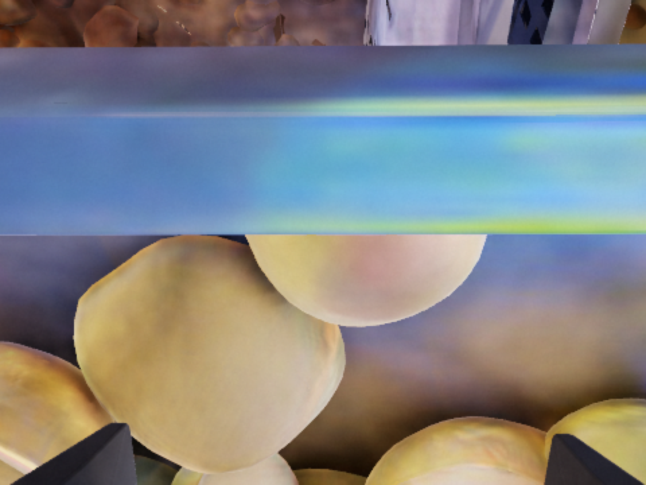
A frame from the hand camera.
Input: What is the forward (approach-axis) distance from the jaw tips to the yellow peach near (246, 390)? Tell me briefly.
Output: Still 4.1 cm.
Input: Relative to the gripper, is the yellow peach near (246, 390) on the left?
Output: yes
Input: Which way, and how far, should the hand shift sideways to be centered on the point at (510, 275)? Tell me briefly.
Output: 4.1 cm right, more or less.
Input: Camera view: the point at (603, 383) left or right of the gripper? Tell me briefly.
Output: I'm going with right.
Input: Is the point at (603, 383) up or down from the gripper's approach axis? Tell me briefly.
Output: Shift down.
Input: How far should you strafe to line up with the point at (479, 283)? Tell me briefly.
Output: Close to 3.3 cm right.
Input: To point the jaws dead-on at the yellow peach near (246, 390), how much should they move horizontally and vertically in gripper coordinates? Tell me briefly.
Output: It's 2.2 cm left and 1.7 cm down.
